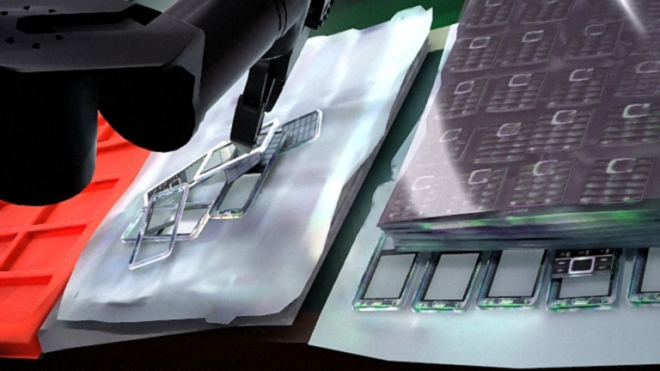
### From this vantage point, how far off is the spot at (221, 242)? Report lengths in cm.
92.8 centimetres

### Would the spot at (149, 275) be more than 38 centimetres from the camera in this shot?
Yes

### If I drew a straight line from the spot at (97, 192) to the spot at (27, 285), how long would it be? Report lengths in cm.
16.7 centimetres

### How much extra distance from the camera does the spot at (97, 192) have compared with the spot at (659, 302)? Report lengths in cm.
62.1 centimetres

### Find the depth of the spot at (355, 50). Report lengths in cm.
108.8 centimetres

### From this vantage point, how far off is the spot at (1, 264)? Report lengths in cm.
119.8 centimetres

